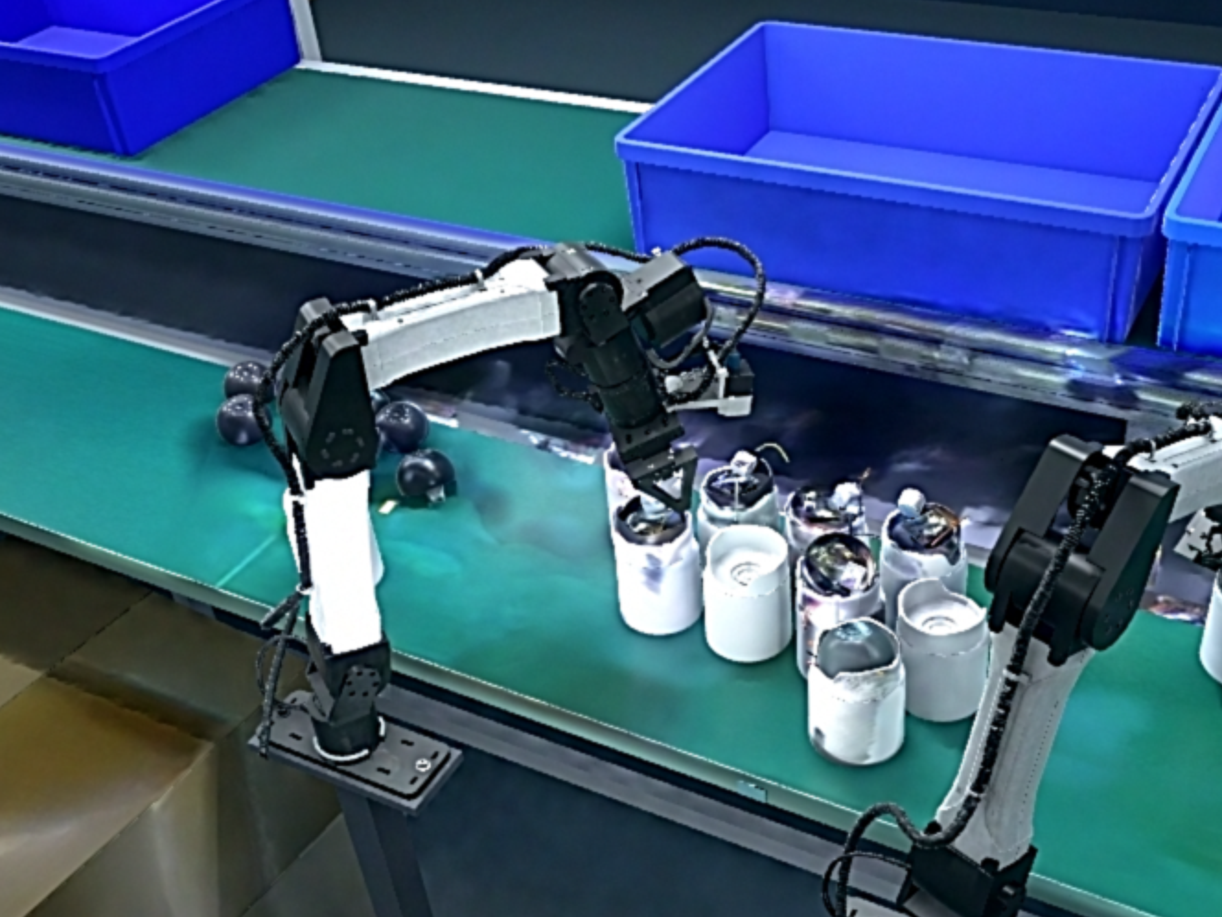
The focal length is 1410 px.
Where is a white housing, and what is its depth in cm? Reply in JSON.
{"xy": [759, 617], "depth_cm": 145.6}
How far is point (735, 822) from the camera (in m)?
2.03
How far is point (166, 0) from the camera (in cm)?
236.7
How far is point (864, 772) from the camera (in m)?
1.36
